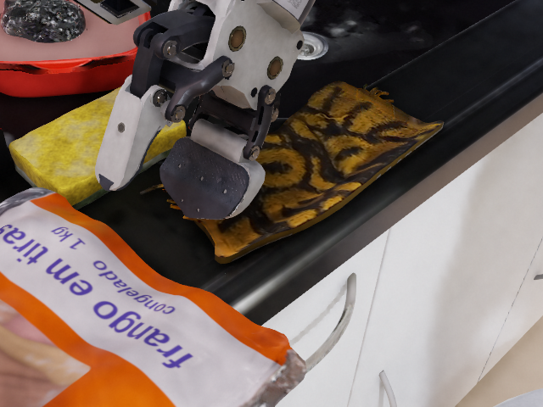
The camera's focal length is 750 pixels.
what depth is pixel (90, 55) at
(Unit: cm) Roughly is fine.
57 centimetres
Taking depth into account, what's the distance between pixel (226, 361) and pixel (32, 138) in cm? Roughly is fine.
23 centimetres
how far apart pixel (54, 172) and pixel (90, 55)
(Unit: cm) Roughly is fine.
13 centimetres
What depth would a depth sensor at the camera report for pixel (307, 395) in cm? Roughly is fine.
63 centimetres
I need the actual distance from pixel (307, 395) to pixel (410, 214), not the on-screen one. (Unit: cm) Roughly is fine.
18 centimetres
